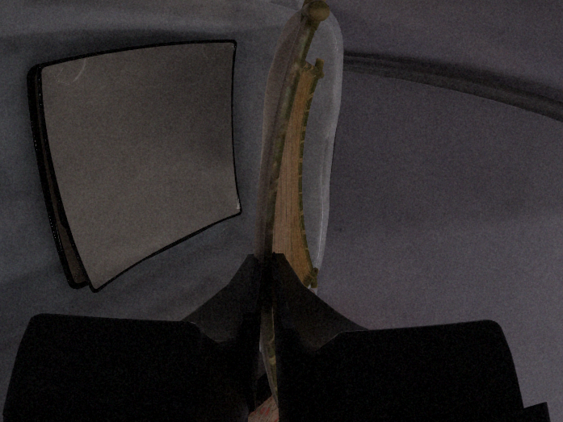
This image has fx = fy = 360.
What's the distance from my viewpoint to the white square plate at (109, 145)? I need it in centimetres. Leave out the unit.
29.9
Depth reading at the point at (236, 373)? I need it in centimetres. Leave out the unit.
6.9
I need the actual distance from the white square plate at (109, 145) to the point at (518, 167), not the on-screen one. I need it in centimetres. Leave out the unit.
60.0
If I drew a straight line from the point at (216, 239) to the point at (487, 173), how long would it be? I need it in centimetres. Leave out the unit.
46.6
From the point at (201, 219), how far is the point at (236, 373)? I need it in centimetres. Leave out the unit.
35.6
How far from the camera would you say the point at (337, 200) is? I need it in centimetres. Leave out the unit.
74.6
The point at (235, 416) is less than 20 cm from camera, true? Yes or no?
yes
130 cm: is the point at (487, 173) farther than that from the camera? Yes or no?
no
